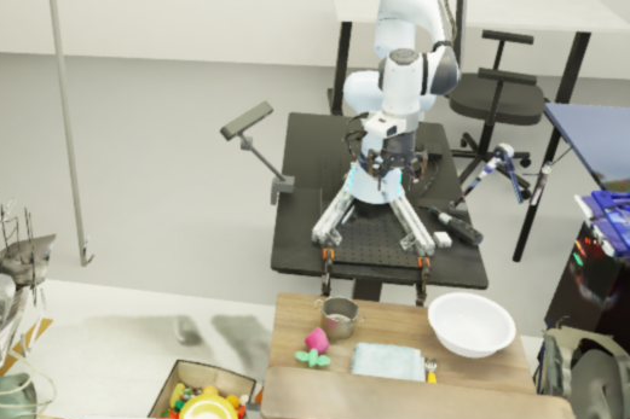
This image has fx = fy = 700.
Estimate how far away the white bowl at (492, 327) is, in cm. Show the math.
Real span ≈ 21.0 cm
Edge pixels: (430, 324), (515, 324)
Span in pixels = 515 - 430 = 85 px
Depth = focal length · real span / span in pixels = 700 · 21.0 / 85 = 172.9 cm
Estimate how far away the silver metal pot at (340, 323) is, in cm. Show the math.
Real span ≈ 11.4 cm
Edge pixels: (339, 297), (339, 340)
Span in pixels = 340 - 297 = 43 px
Depth = focal length · real span / span in pixels = 700 · 11.4 / 43 = 185.6 cm
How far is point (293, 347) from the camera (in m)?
1.727
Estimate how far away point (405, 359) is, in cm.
166.8
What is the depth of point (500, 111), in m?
3.404
